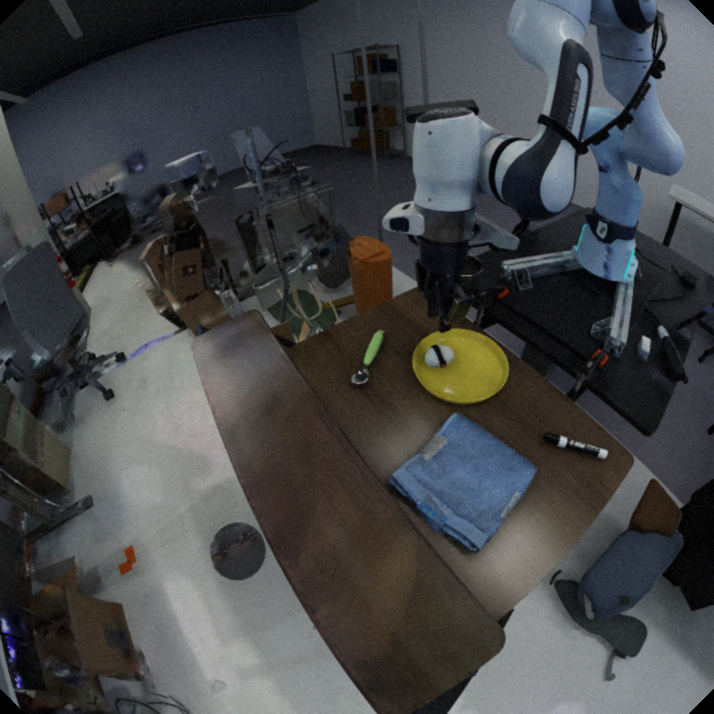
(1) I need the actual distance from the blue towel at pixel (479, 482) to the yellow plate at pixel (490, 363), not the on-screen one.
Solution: 0.254 m
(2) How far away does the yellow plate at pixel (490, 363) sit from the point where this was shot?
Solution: 0.611 m
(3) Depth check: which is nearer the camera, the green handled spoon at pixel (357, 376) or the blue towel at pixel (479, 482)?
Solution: the blue towel
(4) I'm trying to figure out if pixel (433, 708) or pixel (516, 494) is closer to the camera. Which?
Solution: pixel (433, 708)
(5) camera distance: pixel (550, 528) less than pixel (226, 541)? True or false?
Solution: true
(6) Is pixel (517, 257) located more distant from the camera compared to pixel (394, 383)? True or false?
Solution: true
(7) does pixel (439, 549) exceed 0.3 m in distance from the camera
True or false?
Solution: true
